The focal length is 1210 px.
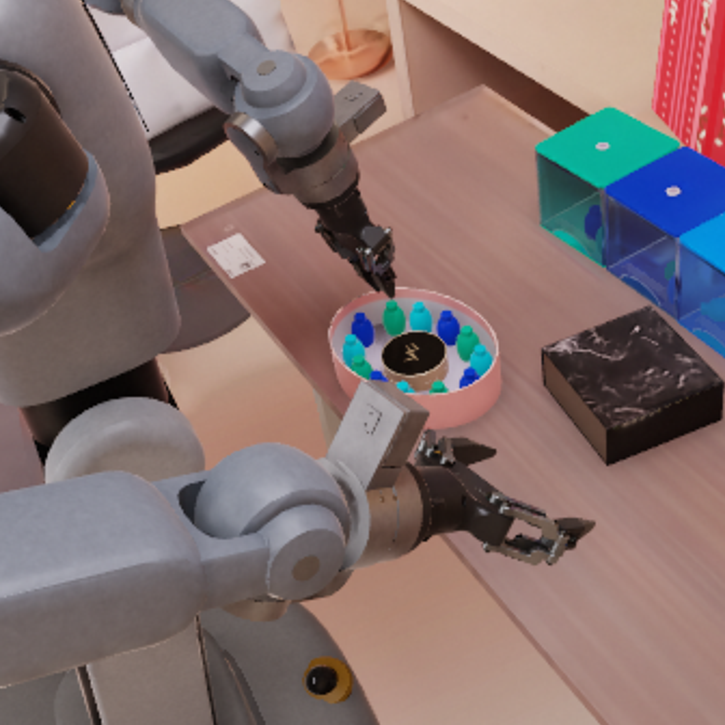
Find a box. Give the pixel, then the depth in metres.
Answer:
(611, 382), 1.250 metres

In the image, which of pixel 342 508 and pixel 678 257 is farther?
pixel 678 257

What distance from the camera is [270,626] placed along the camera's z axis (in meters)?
1.635

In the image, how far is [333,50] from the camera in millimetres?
2949

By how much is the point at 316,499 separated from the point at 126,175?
320 mm

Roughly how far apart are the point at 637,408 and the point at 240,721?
1.999ft

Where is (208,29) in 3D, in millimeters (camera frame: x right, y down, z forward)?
(-151, -326, 1176)

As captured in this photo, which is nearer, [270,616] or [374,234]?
[270,616]

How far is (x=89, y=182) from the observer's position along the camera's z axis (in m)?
0.754

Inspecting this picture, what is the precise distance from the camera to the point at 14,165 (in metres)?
0.696

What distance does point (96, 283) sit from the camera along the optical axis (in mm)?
960

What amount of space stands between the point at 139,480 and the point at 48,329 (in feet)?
0.939

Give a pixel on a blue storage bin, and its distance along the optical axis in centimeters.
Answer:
(685, 195), 135.2 centimeters

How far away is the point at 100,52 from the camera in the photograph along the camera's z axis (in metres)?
0.871

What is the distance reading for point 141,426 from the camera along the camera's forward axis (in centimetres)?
102.7

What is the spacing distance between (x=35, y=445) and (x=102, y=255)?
0.249m

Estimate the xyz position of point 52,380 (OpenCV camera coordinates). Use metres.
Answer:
(-0.261, 0.016, 1.007)

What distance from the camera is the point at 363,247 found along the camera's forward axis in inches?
50.49
